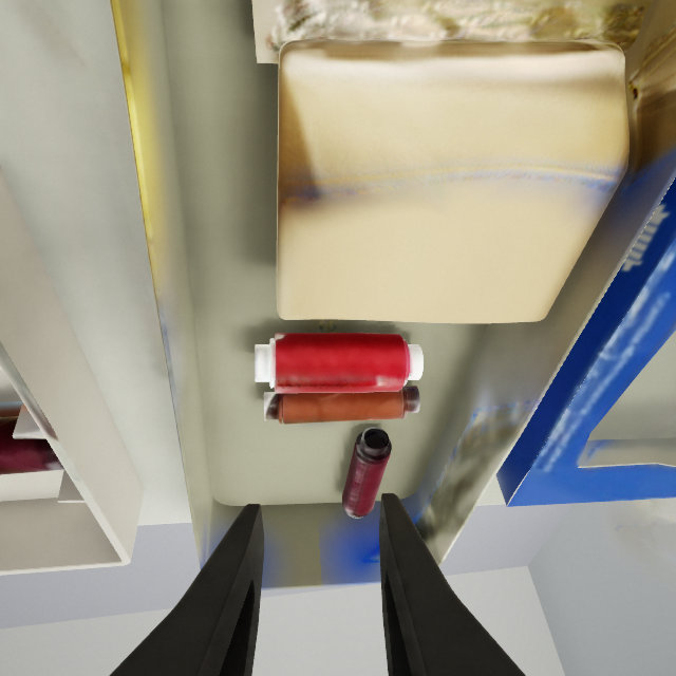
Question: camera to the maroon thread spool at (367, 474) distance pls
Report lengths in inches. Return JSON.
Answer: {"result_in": 9.2}

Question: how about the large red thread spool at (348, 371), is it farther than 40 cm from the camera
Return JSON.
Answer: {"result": false}

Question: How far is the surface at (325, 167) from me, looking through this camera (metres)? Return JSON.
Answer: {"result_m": 0.119}

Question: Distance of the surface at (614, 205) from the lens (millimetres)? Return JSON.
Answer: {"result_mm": 128}

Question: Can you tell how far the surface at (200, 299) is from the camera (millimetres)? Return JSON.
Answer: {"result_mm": 176}

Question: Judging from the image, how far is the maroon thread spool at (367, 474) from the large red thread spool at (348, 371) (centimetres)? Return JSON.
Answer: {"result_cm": 7.5}

